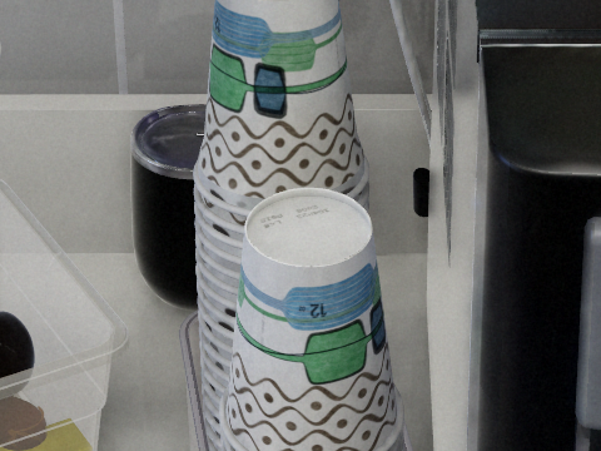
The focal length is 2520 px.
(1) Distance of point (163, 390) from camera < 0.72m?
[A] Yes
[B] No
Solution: B
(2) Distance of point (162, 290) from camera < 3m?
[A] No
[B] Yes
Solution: B
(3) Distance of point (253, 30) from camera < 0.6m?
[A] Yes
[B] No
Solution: B
